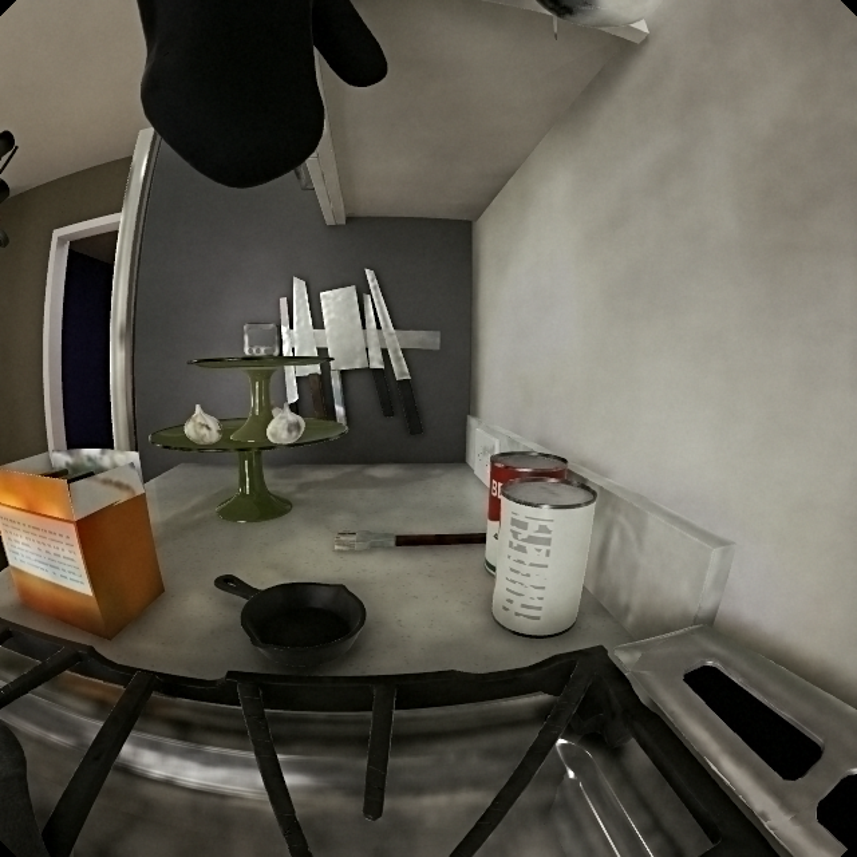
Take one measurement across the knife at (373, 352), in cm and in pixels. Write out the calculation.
Real size: about 23.2 cm
Edge pixels: (364, 303), (387, 416)
Size in the image = sqrt((387 - 364)^2 + (416 - 303)^2) = 115 px
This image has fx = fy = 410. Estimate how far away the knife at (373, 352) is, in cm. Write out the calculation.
Distance from the camera = focal length * real size / size in the image = 410 * 23.2 / 115 = 82.7 cm
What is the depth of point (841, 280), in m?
0.117
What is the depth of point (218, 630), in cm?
26.7
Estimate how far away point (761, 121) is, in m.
0.136
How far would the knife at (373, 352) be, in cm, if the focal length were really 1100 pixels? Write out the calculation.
Distance from the camera = focal length * real size / size in the image = 1100 * 23.2 / 115 = 221.9 cm
